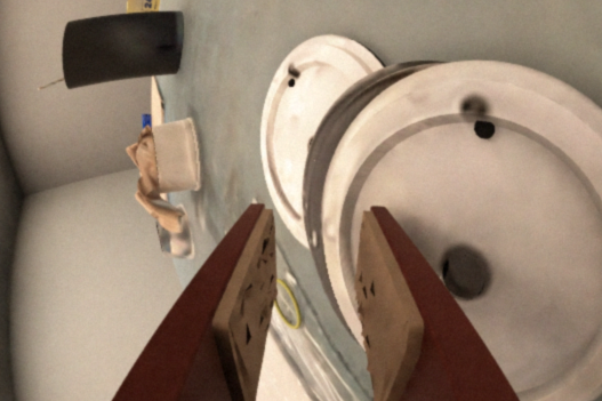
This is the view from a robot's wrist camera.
right shift needed to reach the off-white short cylinder seen at (187, 174)? True or false?
False.

Does the beige cloth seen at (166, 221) appear on the right-hand side relative to the gripper? True or false?
False.

How far above or below the gripper's pointing line is the point at (184, 146) in the wrist camera image in cm?
up: 0.4

how far do the fingers have to go forward to get to the point at (184, 146)
Measure in cm. Just the number.
21.3

Is the closest approach of the TCP's axis to the point at (306, 51) within 2 centimetres? True or false?
False.

How far away from the viewer does the beige cloth sit in cm? Just the number.
28.1

Where's the point at (184, 146) relative to the claw, left or right?
left

